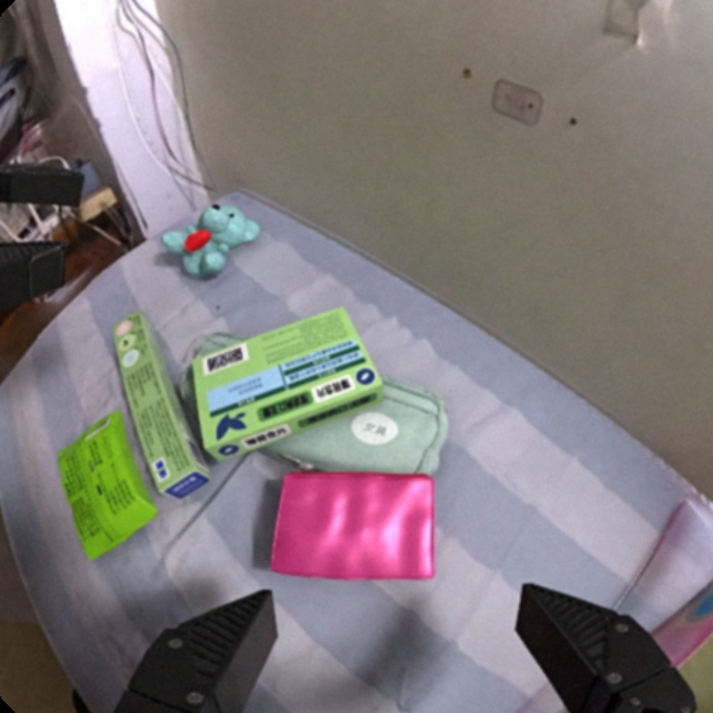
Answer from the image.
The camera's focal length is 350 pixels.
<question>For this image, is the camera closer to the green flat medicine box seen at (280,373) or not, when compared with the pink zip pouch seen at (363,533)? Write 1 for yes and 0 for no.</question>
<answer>0</answer>
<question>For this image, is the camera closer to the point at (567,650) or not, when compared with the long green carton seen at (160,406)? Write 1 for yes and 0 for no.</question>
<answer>1</answer>
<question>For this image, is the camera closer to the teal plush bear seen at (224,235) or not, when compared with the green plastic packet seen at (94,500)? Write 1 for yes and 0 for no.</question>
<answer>0</answer>
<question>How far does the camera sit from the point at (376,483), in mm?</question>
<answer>203 mm</answer>
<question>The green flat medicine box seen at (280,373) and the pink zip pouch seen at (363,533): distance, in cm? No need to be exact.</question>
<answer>12 cm</answer>
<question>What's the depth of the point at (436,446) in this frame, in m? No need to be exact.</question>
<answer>0.22 m</answer>
